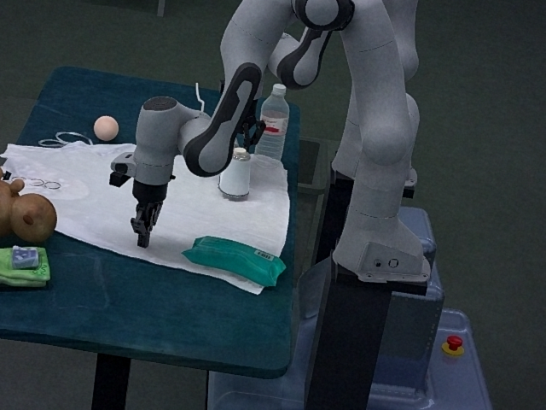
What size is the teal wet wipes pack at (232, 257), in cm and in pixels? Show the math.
True size: about 21.4 cm
Edge pixels: (192, 245), (280, 273)
Size in the image = sqrt((280 - 192)^2 + (273 - 245)^2) = 92 px
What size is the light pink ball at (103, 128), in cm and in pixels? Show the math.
True size: about 6.3 cm
Edge pixels: (93, 128), (118, 128)
Size in the image = 118 - 93 = 25 px
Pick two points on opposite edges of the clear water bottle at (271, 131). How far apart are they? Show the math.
True size: about 20.0 cm
Edge pixels: (266, 168), (278, 93)
Size in the image = sqrt((278 - 266)^2 + (168 - 93)^2) = 76 px
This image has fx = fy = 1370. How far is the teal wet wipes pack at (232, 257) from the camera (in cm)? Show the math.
Distance = focal length * true size / size in the image = 1370 * 21.4 / 92 = 318.7 cm
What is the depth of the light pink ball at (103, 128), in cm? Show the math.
Distance = focal length * true size / size in the image = 1370 * 6.3 / 25 = 345.2 cm
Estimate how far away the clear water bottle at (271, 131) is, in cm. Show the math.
Distance = focal length * true size / size in the image = 1370 * 20.0 / 76 = 360.5 cm
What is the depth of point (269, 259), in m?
2.995
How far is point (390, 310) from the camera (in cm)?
330.4
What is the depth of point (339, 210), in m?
3.544
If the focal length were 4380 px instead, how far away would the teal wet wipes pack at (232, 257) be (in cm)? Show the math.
Distance = focal length * true size / size in the image = 4380 * 21.4 / 92 = 1018.8 cm
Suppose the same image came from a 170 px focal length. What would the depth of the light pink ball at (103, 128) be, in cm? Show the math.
Distance = focal length * true size / size in the image = 170 * 6.3 / 25 = 42.8 cm
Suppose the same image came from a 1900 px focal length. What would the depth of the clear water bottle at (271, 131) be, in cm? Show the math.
Distance = focal length * true size / size in the image = 1900 * 20.0 / 76 = 500.0 cm
